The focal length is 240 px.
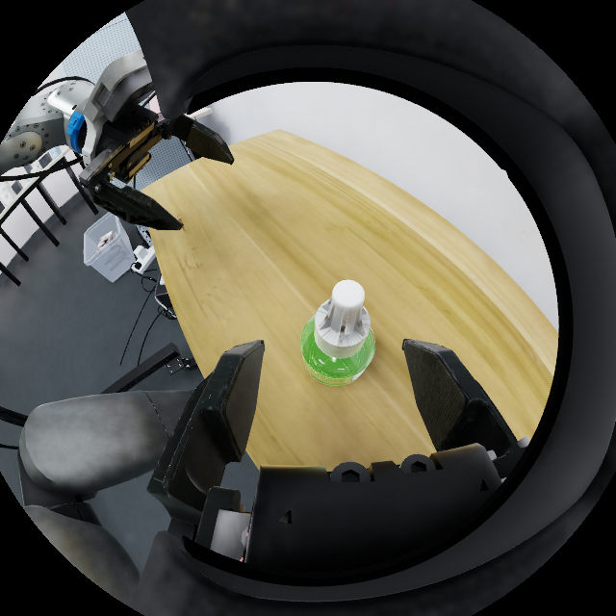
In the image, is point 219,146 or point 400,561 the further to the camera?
point 219,146

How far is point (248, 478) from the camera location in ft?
2.10

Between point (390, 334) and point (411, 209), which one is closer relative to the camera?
point (390, 334)

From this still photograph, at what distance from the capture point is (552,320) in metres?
0.17

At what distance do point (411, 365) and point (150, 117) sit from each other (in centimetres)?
23.4

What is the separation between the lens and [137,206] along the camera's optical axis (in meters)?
0.12

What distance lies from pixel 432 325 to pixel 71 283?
2027 mm

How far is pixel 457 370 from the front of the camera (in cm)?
6.6

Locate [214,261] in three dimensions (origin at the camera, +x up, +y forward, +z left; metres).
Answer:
(0.044, 0.211, 0.088)

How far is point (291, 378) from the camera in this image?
0.16 meters

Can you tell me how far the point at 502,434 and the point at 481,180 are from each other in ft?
0.79

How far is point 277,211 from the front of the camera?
243 millimetres

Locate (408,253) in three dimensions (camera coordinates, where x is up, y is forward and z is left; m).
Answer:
(0.051, 0.208, -0.094)

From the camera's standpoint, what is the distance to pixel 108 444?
140mm

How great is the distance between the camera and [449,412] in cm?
6.2

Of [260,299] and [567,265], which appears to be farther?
[260,299]

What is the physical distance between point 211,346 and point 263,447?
0.269 feet

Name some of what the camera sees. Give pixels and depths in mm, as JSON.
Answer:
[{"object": "green liquid bottle", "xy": [322, 365], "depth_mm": 129}, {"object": "translucent bin", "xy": [116, 255], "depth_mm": 989}]
